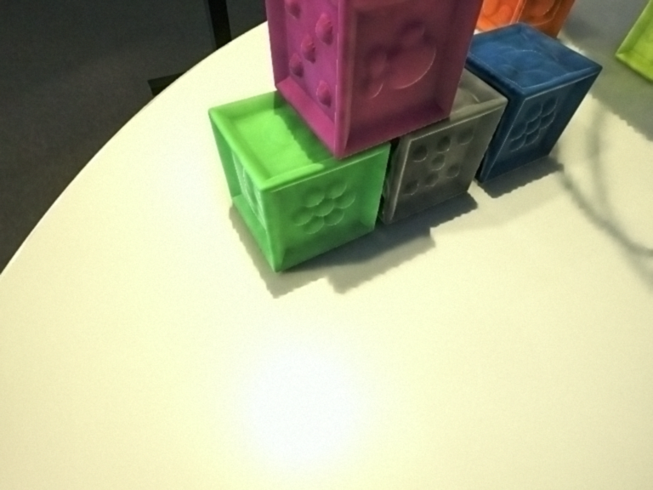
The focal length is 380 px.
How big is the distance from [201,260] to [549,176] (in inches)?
7.59

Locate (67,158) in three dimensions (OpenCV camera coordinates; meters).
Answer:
(-0.886, -0.295, 1.316)

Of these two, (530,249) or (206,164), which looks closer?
(530,249)

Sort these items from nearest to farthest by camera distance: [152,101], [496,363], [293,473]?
[293,473] → [496,363] → [152,101]

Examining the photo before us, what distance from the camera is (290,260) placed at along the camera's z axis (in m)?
0.171

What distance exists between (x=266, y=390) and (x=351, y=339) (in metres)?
0.038

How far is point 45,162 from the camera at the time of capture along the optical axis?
1.303 metres

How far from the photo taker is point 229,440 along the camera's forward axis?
131mm

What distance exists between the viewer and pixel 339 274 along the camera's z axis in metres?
0.173

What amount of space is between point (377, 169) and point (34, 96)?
1.904 m

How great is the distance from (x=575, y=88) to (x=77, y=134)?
161.4 cm

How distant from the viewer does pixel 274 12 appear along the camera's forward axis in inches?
5.43

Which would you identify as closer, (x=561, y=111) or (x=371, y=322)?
(x=371, y=322)

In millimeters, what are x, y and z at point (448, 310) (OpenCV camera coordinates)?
(52, 28, 163)

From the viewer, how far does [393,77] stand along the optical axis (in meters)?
0.125

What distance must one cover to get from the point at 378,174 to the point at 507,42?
116 mm

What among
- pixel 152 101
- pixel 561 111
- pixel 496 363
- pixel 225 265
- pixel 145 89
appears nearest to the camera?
pixel 496 363

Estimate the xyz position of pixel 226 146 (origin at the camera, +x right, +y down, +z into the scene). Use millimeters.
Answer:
(-43, -42, 166)

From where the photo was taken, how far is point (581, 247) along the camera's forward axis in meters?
0.186

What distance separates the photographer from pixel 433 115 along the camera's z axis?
148 millimetres

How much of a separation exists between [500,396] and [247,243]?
0.404 feet

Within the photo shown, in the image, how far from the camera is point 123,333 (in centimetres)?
15.3

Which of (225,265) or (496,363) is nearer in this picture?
(496,363)
